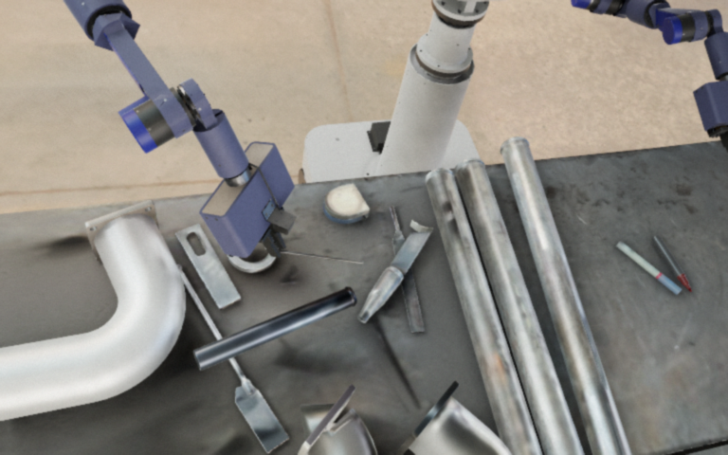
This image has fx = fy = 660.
I want to know how far the steel pipe seen at (536, 216) is from the camera. 118.6 centimeters
For the long chisel seen at (269, 427) and the surface at (210, 247), which is farther from the camera? the surface at (210, 247)
How far back from the lens is the surface at (348, 454)? 87.4 centimeters
Which of the surface at (259, 91) and the surface at (683, 296) is at the front, depth-wise? the surface at (683, 296)
